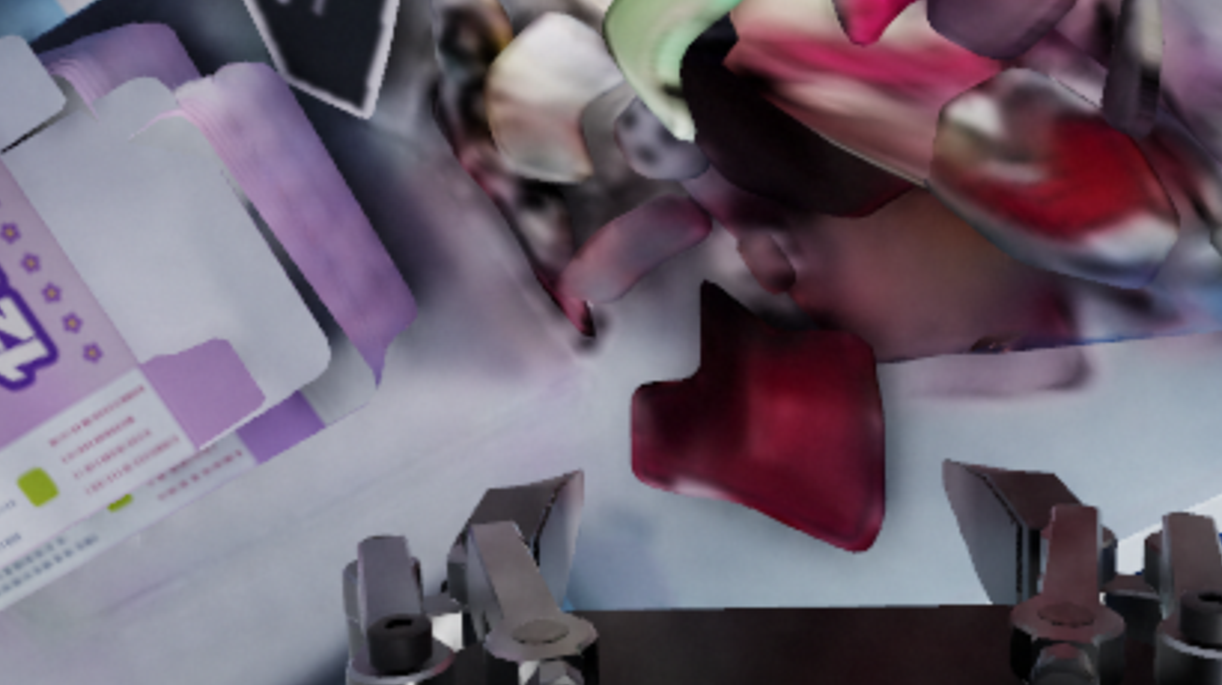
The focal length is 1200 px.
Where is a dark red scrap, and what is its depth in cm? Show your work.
Location: (764, 412)
Edges: (670, 381), (884, 450)
Span in the image = √((884 − 670)² + (450 − 381)²) = 225 px
Real span ≈ 5.1 cm
Depth = focal length × real span / span in the image = 1200 × 5.1 / 225 = 27.2 cm
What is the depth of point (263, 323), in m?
0.227
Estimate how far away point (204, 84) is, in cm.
23.3
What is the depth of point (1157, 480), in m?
0.285
